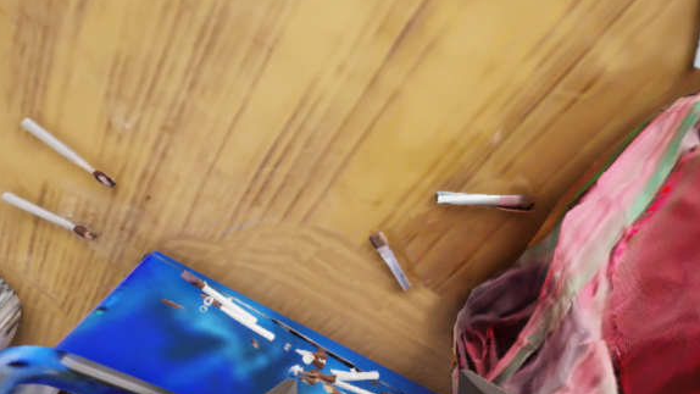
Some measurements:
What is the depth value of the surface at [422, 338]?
The distance from the camera to the surface at [422, 338] is 20.5 cm.

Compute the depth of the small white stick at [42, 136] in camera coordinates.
From where the picture was taken, the small white stick at [42, 136] is about 14.8 cm away.

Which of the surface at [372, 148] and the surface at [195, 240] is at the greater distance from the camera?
Depth comparison of the surface at [372, 148] and the surface at [195, 240]: the farther is the surface at [195, 240].

